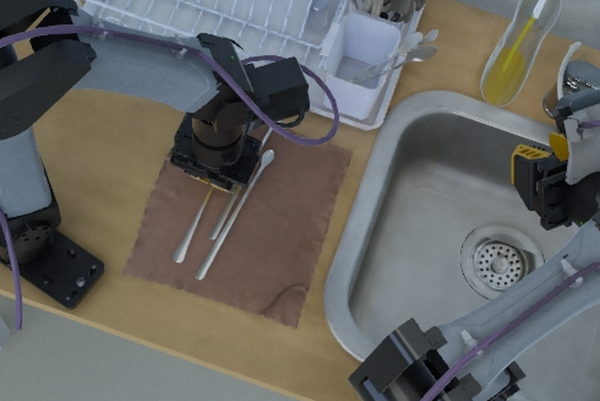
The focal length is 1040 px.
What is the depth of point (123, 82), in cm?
96.3
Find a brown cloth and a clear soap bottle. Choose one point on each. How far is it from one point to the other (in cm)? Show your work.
Brown cloth: at (277, 237), depth ≈ 129.7 cm
Clear soap bottle: at (540, 10), depth ≈ 120.4 cm
Gap across the image ≈ 40.5 cm
Depth gap = 129.7 − 120.4 = 9.3 cm
Distance = √(gap across the image² + depth gap²) = √(40.5² + 9.3²) = 41.6 cm
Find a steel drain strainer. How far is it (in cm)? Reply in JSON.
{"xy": [512, 264], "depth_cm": 150.8}
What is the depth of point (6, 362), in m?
2.102
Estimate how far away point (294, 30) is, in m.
1.407
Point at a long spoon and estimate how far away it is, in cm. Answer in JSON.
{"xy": [425, 52], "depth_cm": 121.7}
